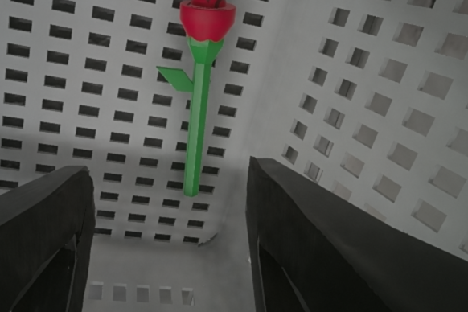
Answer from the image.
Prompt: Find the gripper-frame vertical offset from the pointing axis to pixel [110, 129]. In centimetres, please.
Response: Go 2.9 cm down.

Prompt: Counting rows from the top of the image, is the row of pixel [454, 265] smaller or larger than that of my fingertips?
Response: The row number is larger for pixel [454, 265].

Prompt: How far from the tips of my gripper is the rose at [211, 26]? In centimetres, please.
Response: approx 7.0 cm

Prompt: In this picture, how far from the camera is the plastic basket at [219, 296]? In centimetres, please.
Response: I'd estimate 17.8 cm.

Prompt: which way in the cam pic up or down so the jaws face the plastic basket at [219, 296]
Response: Direction: down.

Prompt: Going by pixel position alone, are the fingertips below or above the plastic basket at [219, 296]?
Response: The fingertips appear above the plastic basket at [219, 296] in the photo.

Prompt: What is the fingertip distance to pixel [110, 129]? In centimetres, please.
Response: Estimated at 9.3 cm.

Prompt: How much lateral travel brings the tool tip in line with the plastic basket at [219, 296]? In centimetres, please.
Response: About 2.0 cm to the right, I think.

